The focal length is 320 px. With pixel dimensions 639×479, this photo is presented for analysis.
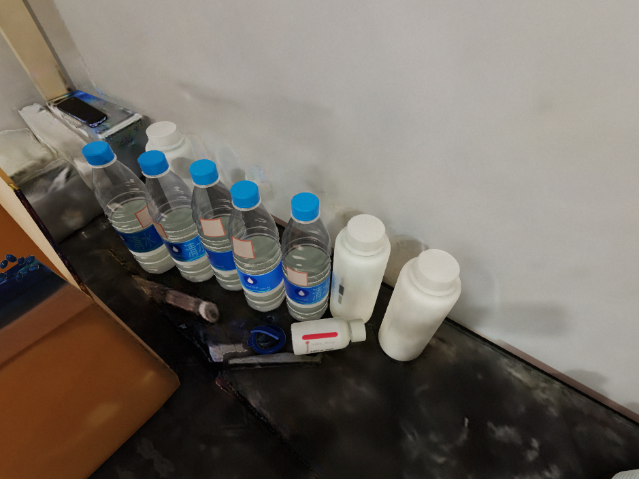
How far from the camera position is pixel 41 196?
533 millimetres

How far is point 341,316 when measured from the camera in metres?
0.47

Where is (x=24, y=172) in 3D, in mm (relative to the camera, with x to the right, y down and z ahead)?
(-536, -121, 608)

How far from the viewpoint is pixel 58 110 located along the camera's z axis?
65.8 cm

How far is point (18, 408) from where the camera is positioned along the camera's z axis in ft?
0.82

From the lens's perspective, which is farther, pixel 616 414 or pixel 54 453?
pixel 616 414

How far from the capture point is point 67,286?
0.675 ft

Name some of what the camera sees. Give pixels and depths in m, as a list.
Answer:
- standing water bottle (264,256): 0.397 m
- grey flat strip (292,360): 0.448 m
- tall white bottle (404,329): 0.385 m

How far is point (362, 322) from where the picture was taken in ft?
1.47

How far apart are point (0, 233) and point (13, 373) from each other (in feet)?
0.63

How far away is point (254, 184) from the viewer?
35.4 cm

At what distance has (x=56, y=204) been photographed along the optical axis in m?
0.56

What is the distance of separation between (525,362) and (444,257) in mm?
273

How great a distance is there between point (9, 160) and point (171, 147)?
358 mm

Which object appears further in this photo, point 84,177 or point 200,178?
point 84,177

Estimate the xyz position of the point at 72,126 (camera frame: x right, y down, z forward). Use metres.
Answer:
(-0.495, -0.226, 0.670)

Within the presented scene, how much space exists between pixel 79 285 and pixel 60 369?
79mm

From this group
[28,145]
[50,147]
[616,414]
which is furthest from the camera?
[50,147]
